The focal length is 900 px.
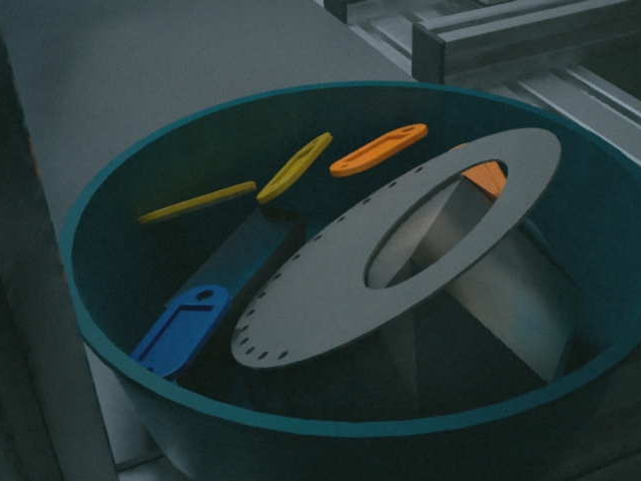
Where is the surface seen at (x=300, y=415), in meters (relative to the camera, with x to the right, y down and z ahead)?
(-0.005, 0.045, 0.234)

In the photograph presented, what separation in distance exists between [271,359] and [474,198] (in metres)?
0.08

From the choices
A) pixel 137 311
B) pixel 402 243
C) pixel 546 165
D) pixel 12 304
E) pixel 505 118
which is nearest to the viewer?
pixel 12 304

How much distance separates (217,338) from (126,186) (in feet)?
0.21

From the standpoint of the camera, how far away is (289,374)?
0.792 feet

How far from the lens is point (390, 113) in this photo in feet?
1.11

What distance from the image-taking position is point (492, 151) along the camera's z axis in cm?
26.3

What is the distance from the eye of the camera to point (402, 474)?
21.1 cm

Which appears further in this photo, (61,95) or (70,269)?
(61,95)

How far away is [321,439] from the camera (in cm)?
19.6

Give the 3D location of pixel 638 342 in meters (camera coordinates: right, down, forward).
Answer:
(0.076, 0.024, 0.215)

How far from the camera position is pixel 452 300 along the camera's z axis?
23.8 cm

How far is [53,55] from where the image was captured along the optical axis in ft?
1.69

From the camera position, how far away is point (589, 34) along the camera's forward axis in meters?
0.48

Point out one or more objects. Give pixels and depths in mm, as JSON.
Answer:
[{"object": "flat grey plate", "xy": [306, 329], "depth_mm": 230}]

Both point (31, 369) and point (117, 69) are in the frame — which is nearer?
point (31, 369)

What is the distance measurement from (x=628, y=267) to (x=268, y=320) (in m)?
0.11

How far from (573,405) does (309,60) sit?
31.7cm
